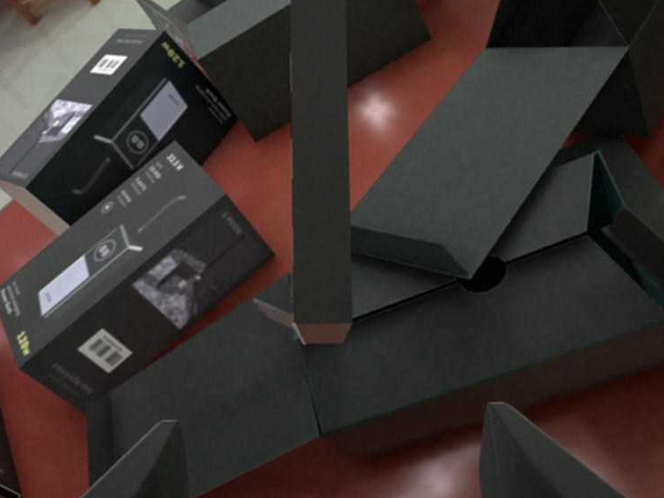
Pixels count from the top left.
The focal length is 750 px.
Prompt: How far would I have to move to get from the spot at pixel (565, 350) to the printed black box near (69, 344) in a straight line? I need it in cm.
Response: About 32.7 cm

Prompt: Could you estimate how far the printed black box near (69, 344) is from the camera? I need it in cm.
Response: About 50.6 cm

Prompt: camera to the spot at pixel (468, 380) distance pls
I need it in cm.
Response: About 35.1 cm

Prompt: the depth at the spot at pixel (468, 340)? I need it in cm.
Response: About 35.5 cm

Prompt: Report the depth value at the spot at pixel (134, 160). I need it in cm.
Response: About 63.2 cm

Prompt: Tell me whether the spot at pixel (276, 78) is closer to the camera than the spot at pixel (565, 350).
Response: No

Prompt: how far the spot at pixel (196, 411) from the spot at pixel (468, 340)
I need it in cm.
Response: About 17.2 cm

